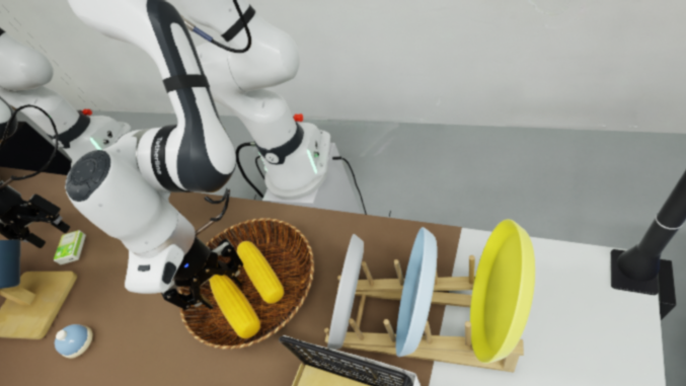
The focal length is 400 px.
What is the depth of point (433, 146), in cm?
194.1
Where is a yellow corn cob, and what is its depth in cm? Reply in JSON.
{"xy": [232, 301], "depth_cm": 73.6}
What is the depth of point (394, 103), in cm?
200.2
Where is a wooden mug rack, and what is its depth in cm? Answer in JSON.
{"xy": [17, 318], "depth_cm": 89.7}
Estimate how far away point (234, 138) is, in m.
2.35
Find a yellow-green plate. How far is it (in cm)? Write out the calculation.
Position in the image: (507, 297)
Opposite edges: (491, 362), (514, 222)
Apparent size = √((514 - 491)² + (362 - 222)²) = 142 px
True size ≈ 18.2 cm
Distance from the camera = focal length · true size / apparent size = 400 · 18.2 / 142 = 51.3 cm
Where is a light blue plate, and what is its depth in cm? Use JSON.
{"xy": [414, 285], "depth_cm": 66.1}
